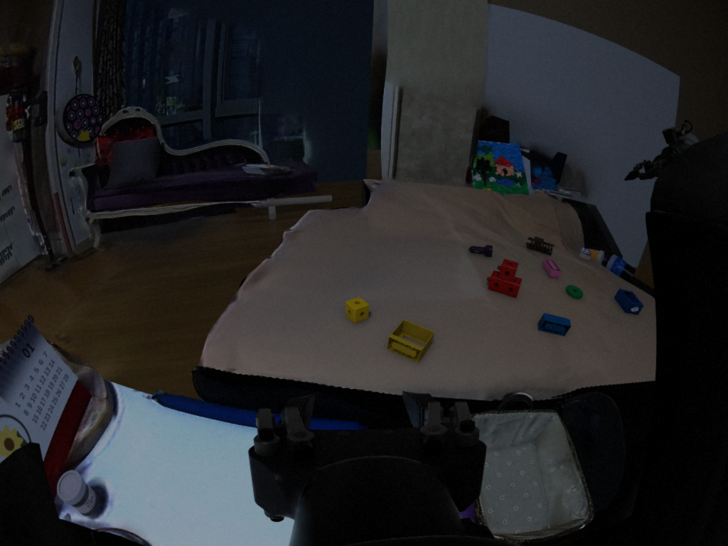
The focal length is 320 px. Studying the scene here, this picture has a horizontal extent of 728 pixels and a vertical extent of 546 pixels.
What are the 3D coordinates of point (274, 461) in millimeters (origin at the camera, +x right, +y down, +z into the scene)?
(-32, 67, 97)

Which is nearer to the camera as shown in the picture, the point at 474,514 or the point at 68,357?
the point at 474,514

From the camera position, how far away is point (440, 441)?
10.4 cm

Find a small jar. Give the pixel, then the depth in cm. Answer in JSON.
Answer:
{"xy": [78, 498], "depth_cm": 23.0}

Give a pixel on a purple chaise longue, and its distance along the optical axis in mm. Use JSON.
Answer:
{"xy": [200, 180], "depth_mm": 1671}

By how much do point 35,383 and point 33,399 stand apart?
26mm

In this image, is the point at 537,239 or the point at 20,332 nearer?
the point at 20,332

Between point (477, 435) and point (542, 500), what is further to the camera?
point (542, 500)

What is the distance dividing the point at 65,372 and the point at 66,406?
0.057 metres

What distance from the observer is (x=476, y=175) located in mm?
1282

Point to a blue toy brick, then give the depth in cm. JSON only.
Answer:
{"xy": [548, 320], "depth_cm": 56.0}

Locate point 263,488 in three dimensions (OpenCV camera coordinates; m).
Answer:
(-0.037, 0.079, 0.095)

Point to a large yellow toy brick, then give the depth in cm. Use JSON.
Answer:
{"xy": [407, 330], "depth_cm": 59.8}

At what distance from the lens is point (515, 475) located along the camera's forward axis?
44.0cm

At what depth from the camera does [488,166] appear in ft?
4.155

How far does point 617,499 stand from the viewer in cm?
38.8

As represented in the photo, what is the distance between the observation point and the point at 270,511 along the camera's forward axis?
93mm

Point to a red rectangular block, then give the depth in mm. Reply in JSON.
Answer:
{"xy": [497, 284], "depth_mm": 681}

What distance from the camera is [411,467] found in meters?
0.079

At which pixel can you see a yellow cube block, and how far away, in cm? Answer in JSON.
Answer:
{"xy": [355, 312], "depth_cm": 61.2}

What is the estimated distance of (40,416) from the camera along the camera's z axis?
271 millimetres

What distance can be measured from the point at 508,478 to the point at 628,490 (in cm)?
28.6

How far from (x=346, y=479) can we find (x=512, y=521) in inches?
20.10
